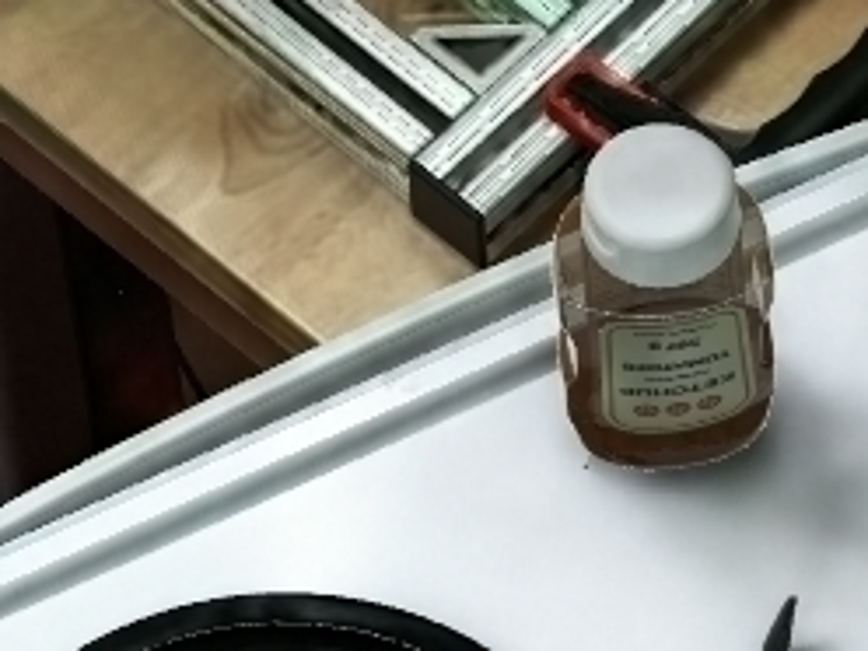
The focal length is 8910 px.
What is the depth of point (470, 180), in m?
3.333
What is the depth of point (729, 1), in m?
3.386
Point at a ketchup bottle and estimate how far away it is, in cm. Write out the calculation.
Location: (659, 341)
Edge pixels: (560, 335), (769, 321)
Apparent size = √((769 - 560)² + (335 - 321)²) = 209 px
Physical size ≈ 7.2 cm
Depth = focal length × physical size / apparent size = 8910 × 7.2 / 209 = 306.9 cm
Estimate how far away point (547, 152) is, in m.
3.339
